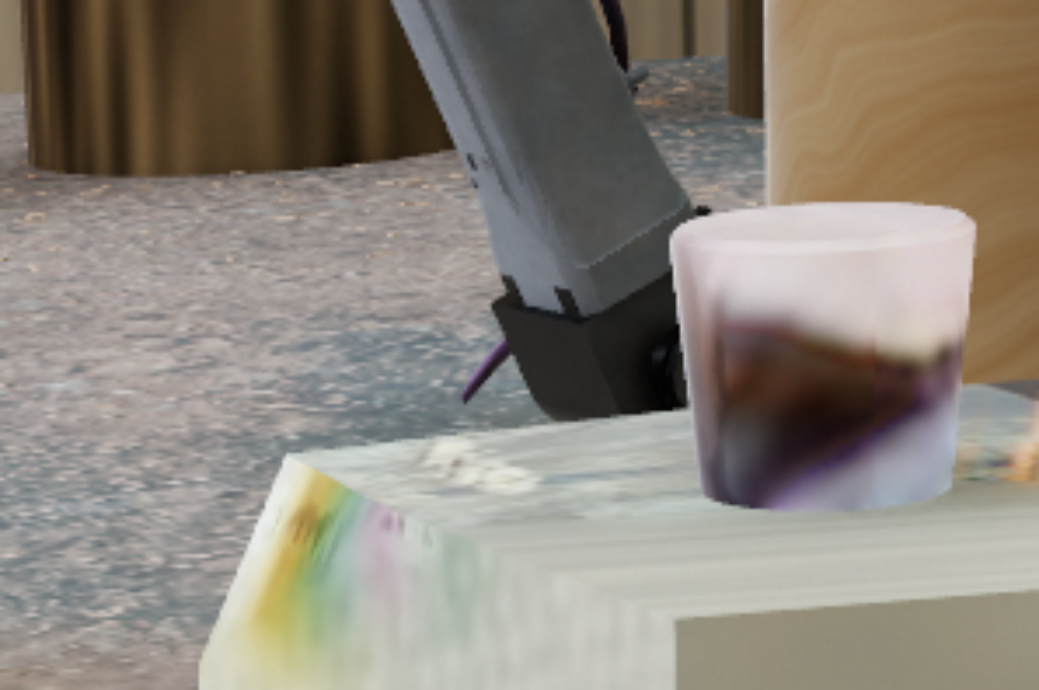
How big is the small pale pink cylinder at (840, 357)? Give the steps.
Actual size ≈ 5.4 cm
Opposite edges: (683, 357), (961, 357)
Size in the image = 961 - 683 = 278 px
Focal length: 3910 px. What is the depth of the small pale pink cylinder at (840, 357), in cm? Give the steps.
Distance from the camera = focal length · actual size / size in the image = 3910 · 5.4 / 278 = 75.9 cm
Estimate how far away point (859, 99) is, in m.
1.765
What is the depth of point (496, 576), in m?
0.756
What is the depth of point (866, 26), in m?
1.753
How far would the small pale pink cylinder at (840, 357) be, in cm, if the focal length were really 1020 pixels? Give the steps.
Distance from the camera = focal length · actual size / size in the image = 1020 · 5.4 / 278 = 19.8 cm
